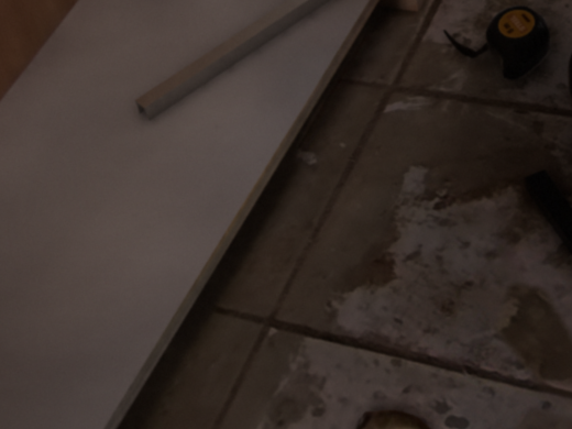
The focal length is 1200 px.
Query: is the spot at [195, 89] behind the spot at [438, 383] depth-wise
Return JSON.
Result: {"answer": true}
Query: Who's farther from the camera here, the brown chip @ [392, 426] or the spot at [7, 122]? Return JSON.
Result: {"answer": "spot at [7, 122]"}
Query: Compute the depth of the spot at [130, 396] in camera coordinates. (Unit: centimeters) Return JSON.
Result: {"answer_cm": 91.6}
